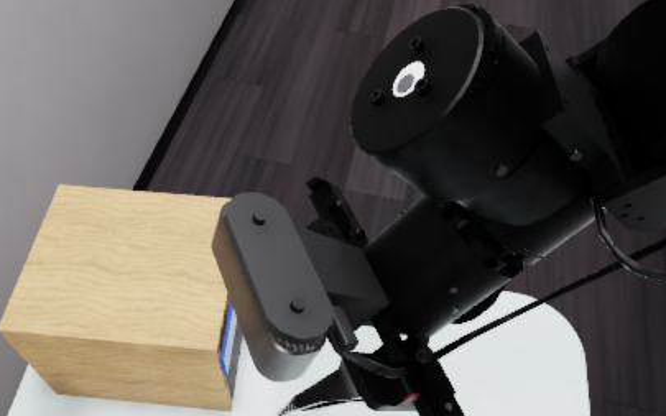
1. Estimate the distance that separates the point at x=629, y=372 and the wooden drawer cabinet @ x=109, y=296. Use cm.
116.4 cm.
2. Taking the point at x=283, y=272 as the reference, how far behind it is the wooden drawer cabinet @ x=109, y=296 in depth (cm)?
14.4 cm.
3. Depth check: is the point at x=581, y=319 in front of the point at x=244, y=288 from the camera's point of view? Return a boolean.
False
